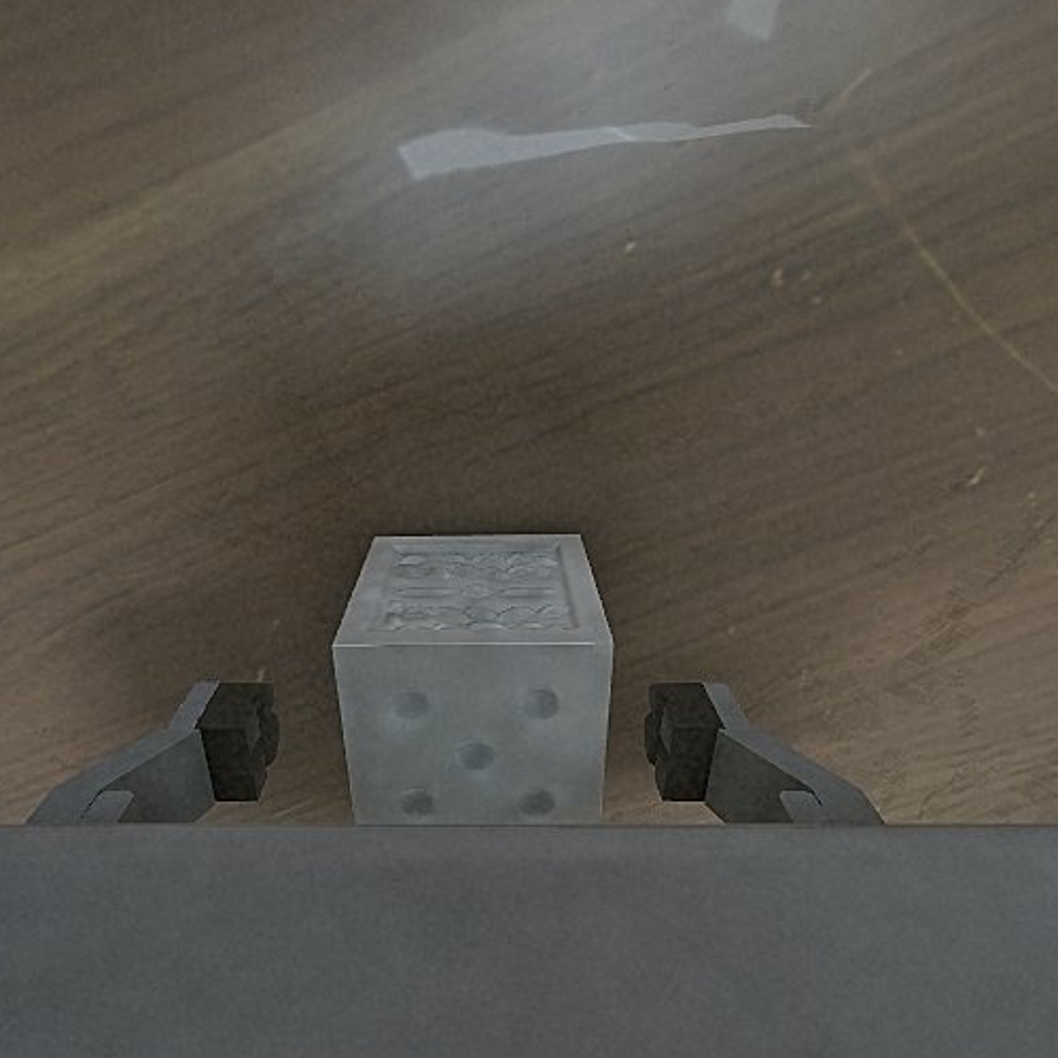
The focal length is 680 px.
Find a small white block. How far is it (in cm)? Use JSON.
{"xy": [495, 620], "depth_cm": 13.8}
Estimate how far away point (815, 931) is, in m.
0.077
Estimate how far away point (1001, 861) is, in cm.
8.6
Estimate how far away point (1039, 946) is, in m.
0.076
